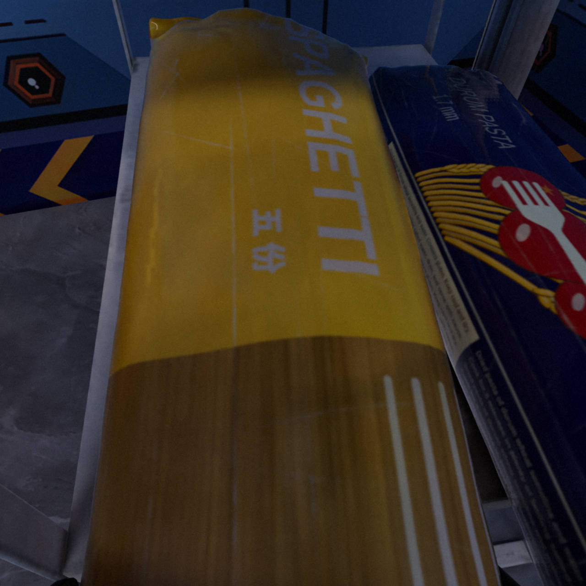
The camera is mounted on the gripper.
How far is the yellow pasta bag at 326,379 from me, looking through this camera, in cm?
~8.7 centimetres.
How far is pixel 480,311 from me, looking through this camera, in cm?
~12.9 centimetres.
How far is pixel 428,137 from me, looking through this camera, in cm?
~17.8 centimetres.
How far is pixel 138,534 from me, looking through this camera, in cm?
~7.9 centimetres.
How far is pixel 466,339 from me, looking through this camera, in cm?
~13.0 centimetres.
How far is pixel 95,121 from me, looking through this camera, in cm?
~42.6 centimetres.
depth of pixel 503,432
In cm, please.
~11.4 centimetres.
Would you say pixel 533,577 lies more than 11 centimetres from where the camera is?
Yes.
